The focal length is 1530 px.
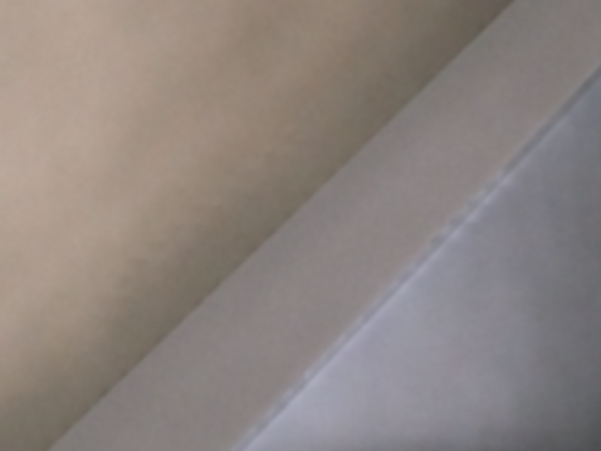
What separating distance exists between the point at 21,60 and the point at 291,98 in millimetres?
28

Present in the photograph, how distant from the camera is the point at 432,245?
0.127 meters

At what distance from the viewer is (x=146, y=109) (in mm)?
129

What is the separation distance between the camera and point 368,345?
12.3cm

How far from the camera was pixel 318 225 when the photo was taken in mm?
138

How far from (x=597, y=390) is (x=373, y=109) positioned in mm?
34

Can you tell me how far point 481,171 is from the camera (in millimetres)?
132

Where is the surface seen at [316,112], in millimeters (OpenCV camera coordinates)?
(1, -10, 142)

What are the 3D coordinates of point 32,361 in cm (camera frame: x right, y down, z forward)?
(-2.2, 1.1, 12.5)

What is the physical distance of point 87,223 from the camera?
0.127 metres

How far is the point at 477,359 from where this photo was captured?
13.2cm

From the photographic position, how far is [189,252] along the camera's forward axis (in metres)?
0.134

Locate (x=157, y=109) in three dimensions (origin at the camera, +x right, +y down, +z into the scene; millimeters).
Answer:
(-12, -10, 130)

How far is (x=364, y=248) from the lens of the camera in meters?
0.131
